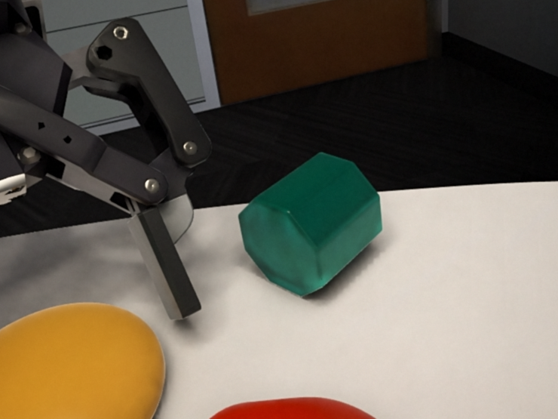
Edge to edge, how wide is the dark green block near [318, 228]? 2.1 inches
